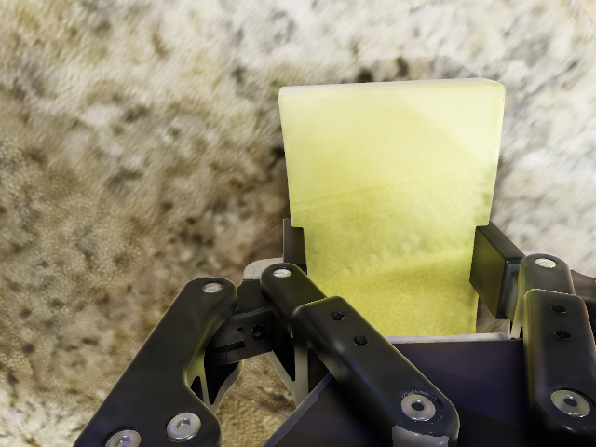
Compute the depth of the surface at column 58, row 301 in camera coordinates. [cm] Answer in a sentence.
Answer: Looking through the camera, the surface at column 58, row 301 is about 18.7 centimetres away.
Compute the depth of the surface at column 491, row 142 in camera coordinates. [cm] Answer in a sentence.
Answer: Looking through the camera, the surface at column 491, row 142 is about 14.4 centimetres away.
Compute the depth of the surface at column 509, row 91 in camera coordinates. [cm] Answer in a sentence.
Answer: Looking through the camera, the surface at column 509, row 91 is about 15.5 centimetres away.
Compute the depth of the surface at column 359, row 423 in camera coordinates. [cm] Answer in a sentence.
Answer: Looking through the camera, the surface at column 359, row 423 is about 8.0 centimetres away.
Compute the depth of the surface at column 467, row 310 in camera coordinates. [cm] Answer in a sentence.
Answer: Looking through the camera, the surface at column 467, row 310 is about 16.6 centimetres away.
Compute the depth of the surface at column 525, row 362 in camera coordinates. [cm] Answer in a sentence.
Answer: Looking through the camera, the surface at column 525, row 362 is about 9.0 centimetres away.
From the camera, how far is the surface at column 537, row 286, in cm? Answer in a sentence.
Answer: In camera coordinates, the surface at column 537, row 286 has a depth of 11.3 centimetres.
